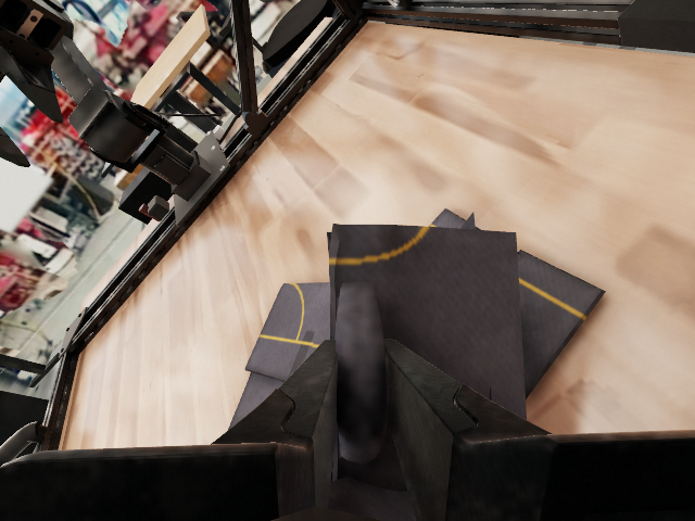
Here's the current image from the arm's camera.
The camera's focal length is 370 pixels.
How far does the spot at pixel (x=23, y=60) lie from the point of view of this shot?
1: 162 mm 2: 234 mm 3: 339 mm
3: 339 mm
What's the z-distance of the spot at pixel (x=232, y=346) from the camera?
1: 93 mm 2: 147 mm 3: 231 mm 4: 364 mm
4: 364 mm
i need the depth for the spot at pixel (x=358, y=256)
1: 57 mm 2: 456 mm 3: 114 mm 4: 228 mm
3: 114 mm
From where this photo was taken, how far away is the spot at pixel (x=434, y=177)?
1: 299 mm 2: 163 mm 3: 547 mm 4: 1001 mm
1: 299 mm
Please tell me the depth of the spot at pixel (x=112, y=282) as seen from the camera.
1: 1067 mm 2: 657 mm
2: 657 mm
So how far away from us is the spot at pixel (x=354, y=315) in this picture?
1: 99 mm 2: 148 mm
1: 99 mm
